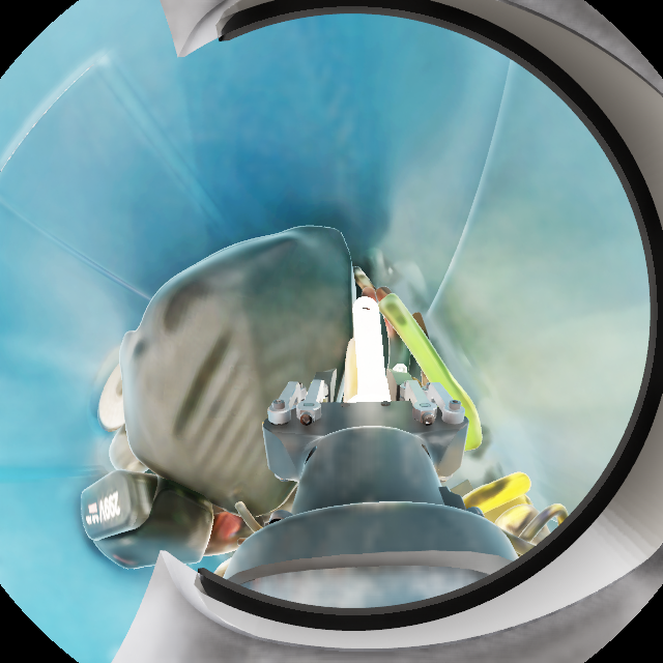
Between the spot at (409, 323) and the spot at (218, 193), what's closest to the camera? the spot at (218, 193)
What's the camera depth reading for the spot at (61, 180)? approximately 118 mm
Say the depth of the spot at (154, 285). approximately 254 mm
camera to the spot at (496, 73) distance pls approximately 76 mm
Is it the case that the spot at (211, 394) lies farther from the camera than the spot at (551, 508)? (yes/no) yes
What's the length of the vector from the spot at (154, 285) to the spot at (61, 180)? approximately 149 mm
